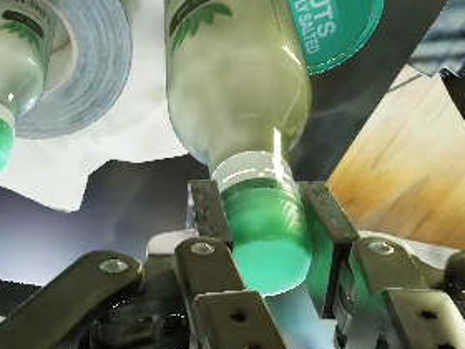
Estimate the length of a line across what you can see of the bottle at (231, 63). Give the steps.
True size ≈ 4.5 cm
Endpoints: (166, 65), (305, 61)
Size in pixels = √((305 - 166)² + (65 - 61)²) = 139 px
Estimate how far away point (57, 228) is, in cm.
60.4
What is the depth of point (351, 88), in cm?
48.3
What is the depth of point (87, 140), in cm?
51.3
